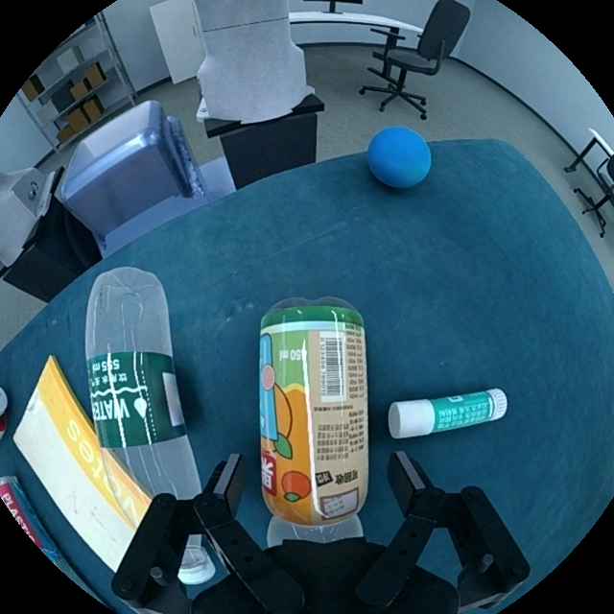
Wrist-cam up/down from the gripper axis toward the blue ball: up
tool-frame planar gripper move to point (x=502, y=207): 9.4 inches to the right, 8.4 inches up
the blue ball left/right from fingers: 2.8 inches to the right
